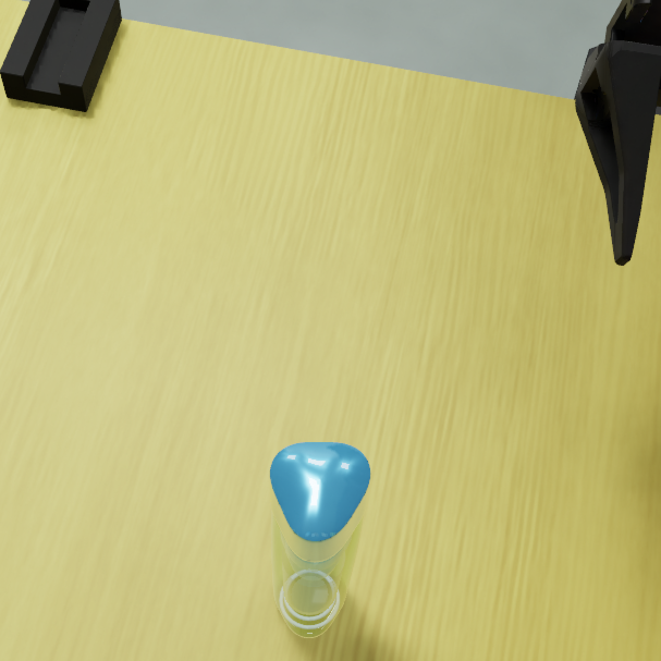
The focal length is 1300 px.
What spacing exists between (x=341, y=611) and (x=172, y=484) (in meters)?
0.105

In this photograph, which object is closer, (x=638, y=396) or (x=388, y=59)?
(x=638, y=396)

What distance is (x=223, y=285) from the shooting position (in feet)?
2.289

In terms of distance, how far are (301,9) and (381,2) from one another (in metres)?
0.114

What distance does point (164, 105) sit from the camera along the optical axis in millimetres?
760

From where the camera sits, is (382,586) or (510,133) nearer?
(382,586)

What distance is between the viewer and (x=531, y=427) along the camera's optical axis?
660 millimetres

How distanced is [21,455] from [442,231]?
0.842 feet

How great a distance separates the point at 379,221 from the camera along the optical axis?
72.3 cm

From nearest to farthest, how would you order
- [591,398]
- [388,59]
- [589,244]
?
1. [591,398]
2. [589,244]
3. [388,59]

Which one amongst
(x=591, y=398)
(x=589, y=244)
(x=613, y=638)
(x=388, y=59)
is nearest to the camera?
(x=613, y=638)

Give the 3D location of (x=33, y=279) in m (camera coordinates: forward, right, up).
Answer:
(0.696, -0.158, 0.027)

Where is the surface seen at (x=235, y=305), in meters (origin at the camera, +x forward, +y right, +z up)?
(0.692, -0.050, 0.013)

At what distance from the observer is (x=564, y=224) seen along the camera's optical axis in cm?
72.6

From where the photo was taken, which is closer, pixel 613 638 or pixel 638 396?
pixel 613 638

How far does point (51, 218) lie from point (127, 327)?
8.3 cm

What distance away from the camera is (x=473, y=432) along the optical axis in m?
0.658

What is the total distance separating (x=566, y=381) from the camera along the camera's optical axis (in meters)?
0.675

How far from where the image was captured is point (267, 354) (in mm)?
677

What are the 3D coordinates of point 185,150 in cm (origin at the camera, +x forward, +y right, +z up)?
(74.3, -8.2, 10.2)

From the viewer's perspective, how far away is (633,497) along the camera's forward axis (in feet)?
2.107

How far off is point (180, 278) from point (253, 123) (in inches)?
4.46

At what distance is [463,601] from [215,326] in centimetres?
19.4
